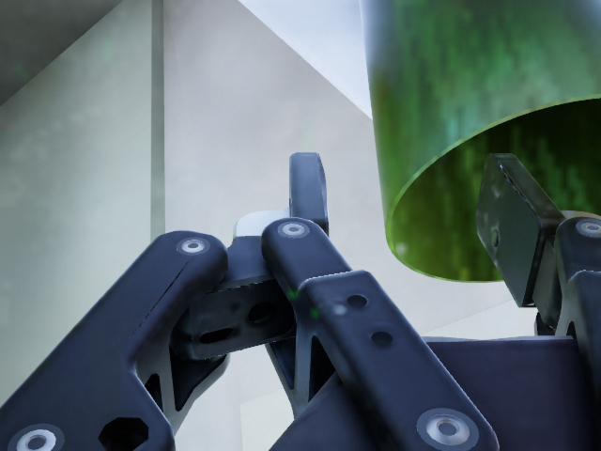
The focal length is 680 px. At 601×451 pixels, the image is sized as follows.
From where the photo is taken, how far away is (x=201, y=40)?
3.682 ft

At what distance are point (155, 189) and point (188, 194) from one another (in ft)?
0.20

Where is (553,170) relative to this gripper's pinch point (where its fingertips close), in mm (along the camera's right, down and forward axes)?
(52, -6, 31)

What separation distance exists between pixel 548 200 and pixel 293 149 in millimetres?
741

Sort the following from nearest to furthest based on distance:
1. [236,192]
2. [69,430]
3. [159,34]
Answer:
1. [69,430]
2. [236,192]
3. [159,34]

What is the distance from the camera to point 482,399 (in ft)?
0.30

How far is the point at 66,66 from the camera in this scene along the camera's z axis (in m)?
1.36

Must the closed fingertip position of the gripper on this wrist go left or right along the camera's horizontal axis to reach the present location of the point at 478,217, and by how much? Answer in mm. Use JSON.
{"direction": "right", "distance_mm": 21}

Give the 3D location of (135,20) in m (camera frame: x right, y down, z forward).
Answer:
(-0.301, -0.375, 1.240)

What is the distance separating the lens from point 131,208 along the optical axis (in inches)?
39.93

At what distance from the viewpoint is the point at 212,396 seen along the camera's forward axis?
31.66 inches

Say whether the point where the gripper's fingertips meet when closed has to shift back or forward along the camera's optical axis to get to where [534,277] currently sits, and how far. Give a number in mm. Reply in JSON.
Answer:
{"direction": "back", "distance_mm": 32}

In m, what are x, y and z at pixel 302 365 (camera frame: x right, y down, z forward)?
(0.000, 0.023, 0.111)

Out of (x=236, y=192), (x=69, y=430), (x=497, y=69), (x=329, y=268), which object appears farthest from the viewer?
(x=236, y=192)

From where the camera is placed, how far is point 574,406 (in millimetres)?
91

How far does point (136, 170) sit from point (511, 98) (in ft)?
3.14

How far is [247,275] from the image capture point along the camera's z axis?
4.84 inches

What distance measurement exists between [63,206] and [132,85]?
23.7cm

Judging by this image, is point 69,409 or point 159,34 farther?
point 159,34

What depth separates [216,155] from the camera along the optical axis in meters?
0.98

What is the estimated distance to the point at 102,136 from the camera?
115.4 cm

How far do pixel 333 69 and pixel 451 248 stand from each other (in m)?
0.09

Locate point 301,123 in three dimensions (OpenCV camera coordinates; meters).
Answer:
(0.002, -0.133, 0.886)

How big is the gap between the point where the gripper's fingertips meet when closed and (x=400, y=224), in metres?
0.02

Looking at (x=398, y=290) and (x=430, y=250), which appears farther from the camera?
(x=398, y=290)

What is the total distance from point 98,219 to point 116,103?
0.736ft

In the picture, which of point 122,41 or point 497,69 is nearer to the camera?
point 497,69
